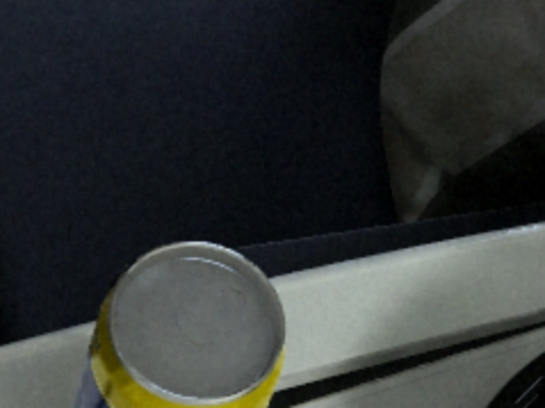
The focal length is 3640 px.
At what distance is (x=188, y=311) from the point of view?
1043mm

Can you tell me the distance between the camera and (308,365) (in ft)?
3.949

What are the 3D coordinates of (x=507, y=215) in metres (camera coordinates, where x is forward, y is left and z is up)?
(1.955, -0.126, -0.006)

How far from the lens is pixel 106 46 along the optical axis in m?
2.171

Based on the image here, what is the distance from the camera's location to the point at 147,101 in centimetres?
215.9

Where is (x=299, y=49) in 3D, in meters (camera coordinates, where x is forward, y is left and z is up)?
(2.194, -0.017, 0.094)

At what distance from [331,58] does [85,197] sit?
0.183 meters

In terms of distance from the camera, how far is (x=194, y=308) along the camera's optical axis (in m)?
1.043

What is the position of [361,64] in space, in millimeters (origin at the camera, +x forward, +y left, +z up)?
(2197, -54, 84)

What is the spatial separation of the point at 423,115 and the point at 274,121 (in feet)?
0.392

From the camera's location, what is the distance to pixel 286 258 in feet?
6.306

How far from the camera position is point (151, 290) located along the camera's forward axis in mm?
1045

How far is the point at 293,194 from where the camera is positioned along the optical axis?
2148 millimetres

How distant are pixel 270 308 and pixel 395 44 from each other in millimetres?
1070

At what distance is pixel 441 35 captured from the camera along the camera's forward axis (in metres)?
2.067
